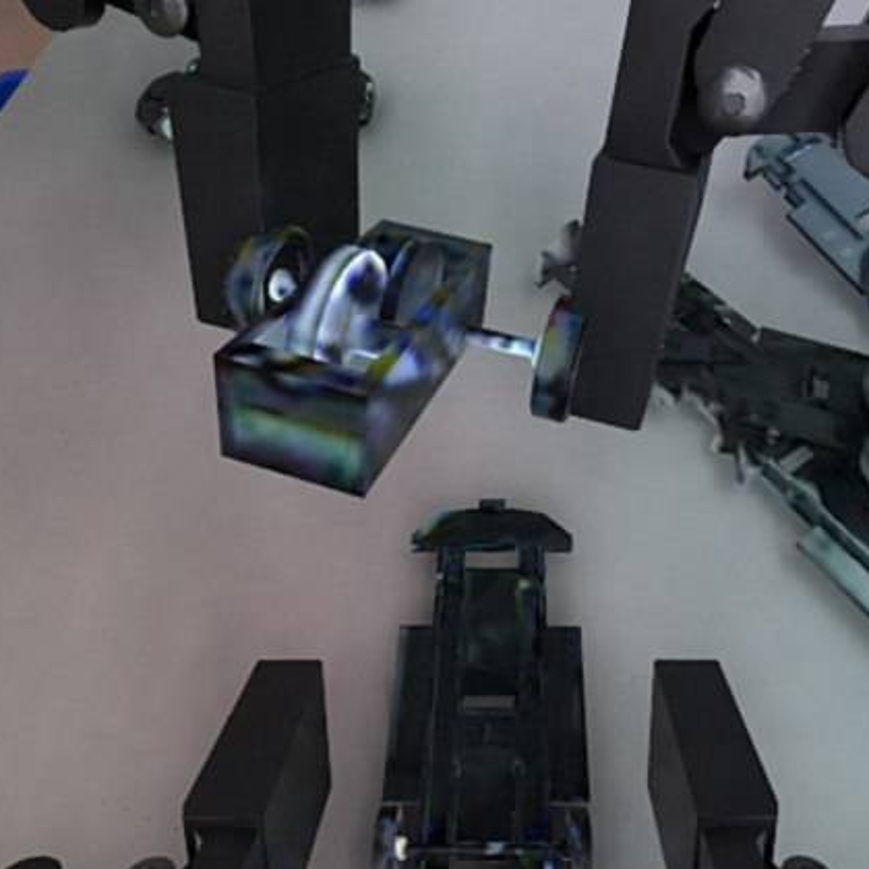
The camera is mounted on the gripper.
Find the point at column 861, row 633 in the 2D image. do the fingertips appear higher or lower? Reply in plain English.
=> In the 2D image, the fingertips appear lower than the point at column 861, row 633.
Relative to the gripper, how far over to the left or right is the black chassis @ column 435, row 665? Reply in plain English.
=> My estimate is 9 mm to the left.
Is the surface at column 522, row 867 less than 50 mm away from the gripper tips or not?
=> Yes
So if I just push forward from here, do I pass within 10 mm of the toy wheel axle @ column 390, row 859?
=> No
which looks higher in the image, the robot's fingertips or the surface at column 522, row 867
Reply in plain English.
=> The robot's fingertips are higher in the image.
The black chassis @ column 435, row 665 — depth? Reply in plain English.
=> The camera is 120 mm from the black chassis @ column 435, row 665.
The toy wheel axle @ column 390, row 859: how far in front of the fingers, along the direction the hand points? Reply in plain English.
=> Something like 7 mm.
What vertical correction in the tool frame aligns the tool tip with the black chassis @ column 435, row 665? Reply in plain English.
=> For the arm to point straight at the black chassis @ column 435, row 665, its up/down shift in the gripper's frame is 13 mm down.
